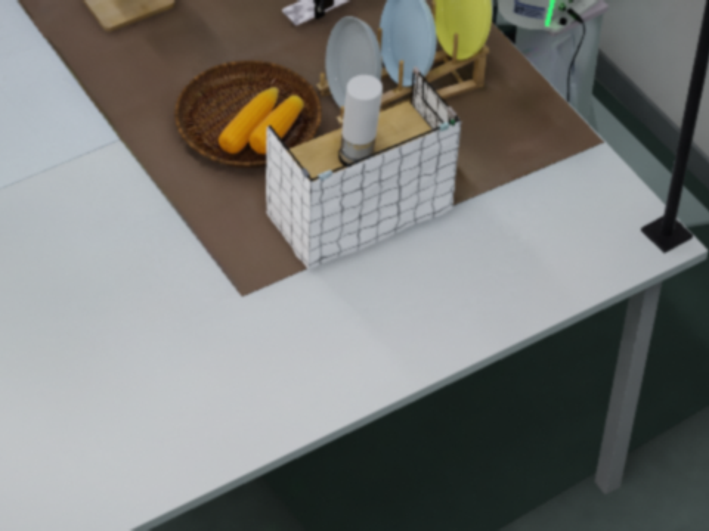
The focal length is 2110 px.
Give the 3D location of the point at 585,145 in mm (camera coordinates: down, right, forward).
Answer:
(-231, 444, 4066)

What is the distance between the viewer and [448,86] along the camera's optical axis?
416.2 centimetres

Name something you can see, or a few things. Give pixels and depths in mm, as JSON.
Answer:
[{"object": "white cylinder", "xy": [356, 120], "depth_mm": 3703}, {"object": "yellow corn", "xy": [263, 105], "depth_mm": 4045}]

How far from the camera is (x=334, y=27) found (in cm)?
407.8

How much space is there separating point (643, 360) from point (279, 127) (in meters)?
0.843

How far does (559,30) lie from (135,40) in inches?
35.16

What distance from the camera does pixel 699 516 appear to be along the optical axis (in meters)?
4.420

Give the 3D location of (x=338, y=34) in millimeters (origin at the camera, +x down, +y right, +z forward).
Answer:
(-447, -30, 4093)

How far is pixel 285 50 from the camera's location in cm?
421.8

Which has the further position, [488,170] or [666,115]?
[666,115]

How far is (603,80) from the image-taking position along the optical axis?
5241 mm

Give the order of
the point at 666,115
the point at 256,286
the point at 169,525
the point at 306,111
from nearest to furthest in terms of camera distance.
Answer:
1. the point at 256,286
2. the point at 306,111
3. the point at 169,525
4. the point at 666,115

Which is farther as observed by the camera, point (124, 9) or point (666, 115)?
point (666, 115)

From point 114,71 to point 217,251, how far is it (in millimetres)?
517

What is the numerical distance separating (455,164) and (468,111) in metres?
0.294

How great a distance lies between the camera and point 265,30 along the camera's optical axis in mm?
4256

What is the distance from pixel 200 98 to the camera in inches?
161.81

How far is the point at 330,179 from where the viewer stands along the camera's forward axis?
12.065ft
